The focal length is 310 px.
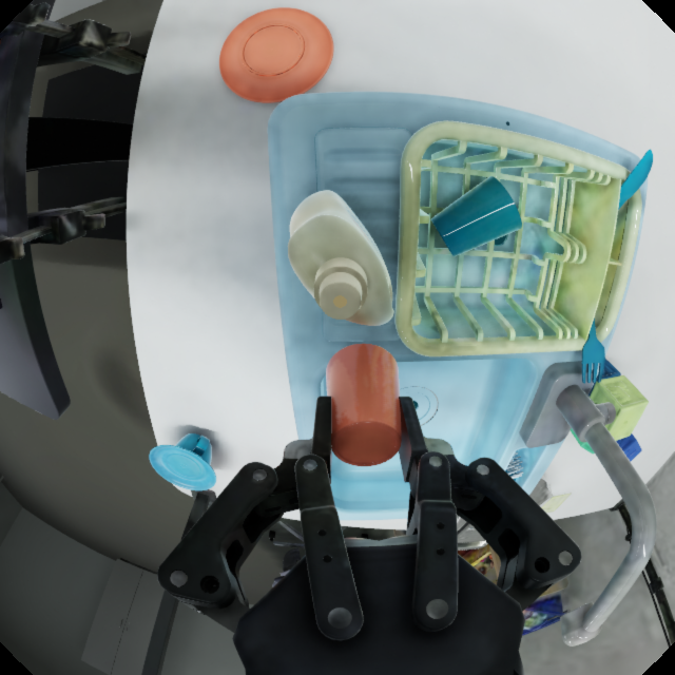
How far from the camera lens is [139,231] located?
258 mm

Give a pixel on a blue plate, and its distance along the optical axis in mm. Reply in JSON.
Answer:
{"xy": [170, 464], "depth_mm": 363}

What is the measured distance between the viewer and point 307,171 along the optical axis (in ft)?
0.487

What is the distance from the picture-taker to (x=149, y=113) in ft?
0.657

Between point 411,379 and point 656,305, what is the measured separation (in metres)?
0.383

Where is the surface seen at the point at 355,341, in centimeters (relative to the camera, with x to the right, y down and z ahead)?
(1.2, 0.2, 19.6)

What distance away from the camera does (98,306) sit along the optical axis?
1.022 m

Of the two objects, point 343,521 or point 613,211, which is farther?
point 343,521

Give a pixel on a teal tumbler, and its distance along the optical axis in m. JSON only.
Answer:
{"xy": [481, 225], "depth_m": 0.174}

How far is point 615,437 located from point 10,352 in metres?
0.674

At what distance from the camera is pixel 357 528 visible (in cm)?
173.8

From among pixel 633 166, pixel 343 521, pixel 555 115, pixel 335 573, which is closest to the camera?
pixel 335 573

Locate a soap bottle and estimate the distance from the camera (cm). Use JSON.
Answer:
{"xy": [310, 227], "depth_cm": 9.6}

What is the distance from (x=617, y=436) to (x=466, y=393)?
0.669ft

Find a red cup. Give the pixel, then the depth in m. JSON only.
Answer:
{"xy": [361, 378], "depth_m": 0.143}

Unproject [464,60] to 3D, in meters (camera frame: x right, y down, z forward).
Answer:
(0.108, -0.234, 0.176)

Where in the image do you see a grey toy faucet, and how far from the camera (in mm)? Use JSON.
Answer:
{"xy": [555, 410], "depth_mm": 210}

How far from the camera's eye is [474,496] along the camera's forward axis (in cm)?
10.1

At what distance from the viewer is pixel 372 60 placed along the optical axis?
184mm

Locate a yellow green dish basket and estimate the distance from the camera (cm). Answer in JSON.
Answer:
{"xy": [586, 270], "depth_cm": 17.7}

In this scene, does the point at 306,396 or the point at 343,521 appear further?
the point at 343,521

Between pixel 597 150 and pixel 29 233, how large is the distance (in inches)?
16.78

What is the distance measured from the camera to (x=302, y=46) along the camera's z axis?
0.171 metres
